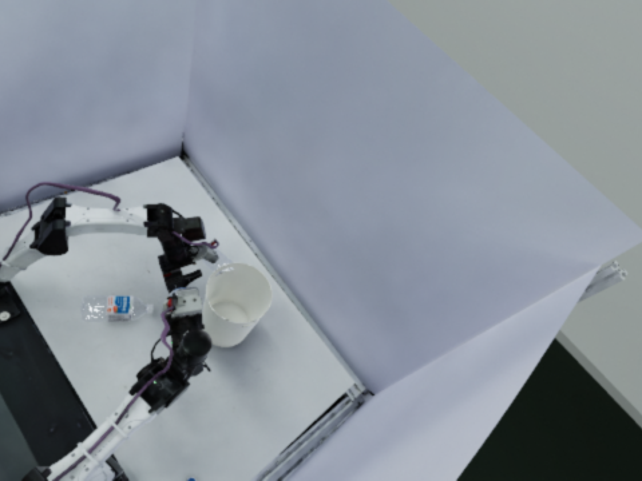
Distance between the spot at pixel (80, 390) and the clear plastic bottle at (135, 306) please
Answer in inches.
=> 10.4 in
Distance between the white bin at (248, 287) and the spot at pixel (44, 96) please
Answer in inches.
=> 31.0 in
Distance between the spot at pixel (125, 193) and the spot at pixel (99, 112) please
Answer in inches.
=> 12.2 in
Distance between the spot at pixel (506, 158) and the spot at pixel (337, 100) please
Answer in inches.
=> 16.5 in
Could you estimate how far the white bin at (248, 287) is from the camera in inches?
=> 54.4 in
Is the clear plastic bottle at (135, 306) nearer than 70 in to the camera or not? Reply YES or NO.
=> YES
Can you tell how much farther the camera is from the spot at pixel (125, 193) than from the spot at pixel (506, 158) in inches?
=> 30.0 in
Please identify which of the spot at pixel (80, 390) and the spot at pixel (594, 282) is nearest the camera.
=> the spot at pixel (594, 282)
